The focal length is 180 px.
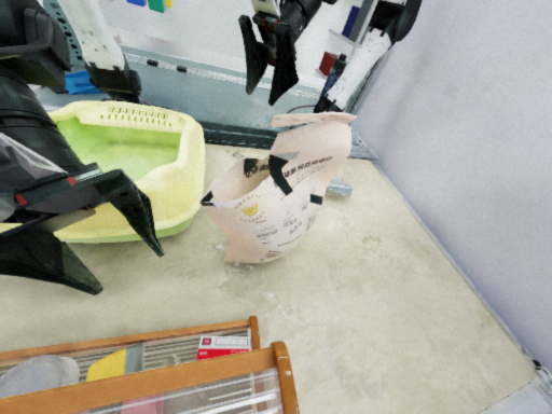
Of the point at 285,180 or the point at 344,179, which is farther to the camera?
the point at 344,179

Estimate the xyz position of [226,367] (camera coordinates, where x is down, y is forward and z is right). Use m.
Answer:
(0.129, 0.147, -0.040)

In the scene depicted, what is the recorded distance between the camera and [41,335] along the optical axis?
0.24m

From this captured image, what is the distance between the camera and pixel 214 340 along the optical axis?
0.830 feet

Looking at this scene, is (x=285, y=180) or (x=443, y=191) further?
(x=443, y=191)

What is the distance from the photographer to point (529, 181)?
1.364 ft

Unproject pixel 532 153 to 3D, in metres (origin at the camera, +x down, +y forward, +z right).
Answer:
(-0.121, 0.412, 0.579)

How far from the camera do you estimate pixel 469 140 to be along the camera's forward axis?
20.22 inches

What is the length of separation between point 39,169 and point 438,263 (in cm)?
73.9

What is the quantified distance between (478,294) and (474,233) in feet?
0.53

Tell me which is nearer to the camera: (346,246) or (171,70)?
(346,246)

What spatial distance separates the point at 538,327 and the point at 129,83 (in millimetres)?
1098

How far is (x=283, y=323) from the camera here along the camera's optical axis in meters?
0.32

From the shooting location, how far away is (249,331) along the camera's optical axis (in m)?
0.28

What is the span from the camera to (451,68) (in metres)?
0.55

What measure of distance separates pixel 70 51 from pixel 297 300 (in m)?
1.08

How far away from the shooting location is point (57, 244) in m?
0.19

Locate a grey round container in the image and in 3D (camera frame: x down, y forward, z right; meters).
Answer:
[74,371], at (0.189, 0.210, -0.232)
